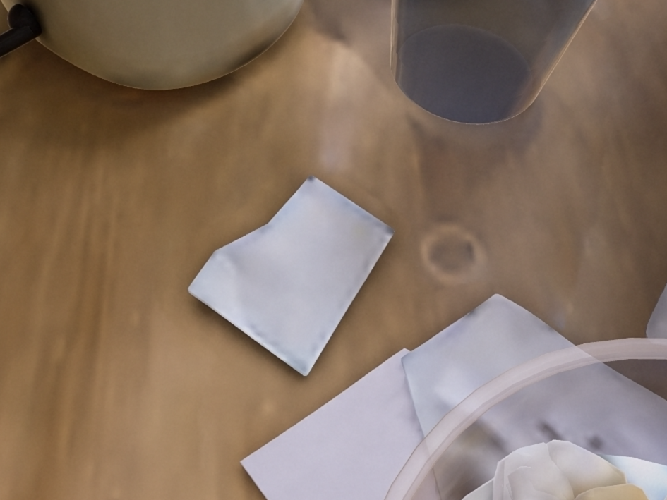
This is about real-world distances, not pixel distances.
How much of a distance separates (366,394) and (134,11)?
0.147m

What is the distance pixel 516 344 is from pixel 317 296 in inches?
2.49

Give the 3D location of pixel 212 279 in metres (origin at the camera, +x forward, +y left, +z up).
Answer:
(0.249, 0.038, -0.009)

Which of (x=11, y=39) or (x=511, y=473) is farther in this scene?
(x=11, y=39)

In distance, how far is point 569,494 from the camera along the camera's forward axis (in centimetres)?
12.3

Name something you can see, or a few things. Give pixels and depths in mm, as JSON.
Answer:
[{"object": "white paper", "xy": [313, 232], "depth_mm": 266}]

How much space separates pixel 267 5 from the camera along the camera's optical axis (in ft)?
0.948

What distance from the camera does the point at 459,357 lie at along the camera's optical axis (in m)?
0.237

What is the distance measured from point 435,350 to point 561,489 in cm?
11.6

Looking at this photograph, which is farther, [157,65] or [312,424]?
[157,65]

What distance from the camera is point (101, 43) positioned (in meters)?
0.274

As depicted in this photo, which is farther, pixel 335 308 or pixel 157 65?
pixel 157 65

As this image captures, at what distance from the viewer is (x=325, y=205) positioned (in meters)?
0.273

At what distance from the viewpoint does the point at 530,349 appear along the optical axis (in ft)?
0.781

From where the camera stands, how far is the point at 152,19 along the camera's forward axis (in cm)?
26.7

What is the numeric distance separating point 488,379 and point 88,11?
177 mm

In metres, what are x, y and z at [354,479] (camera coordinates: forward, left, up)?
(0.223, -0.006, -0.065)

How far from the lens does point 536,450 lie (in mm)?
131
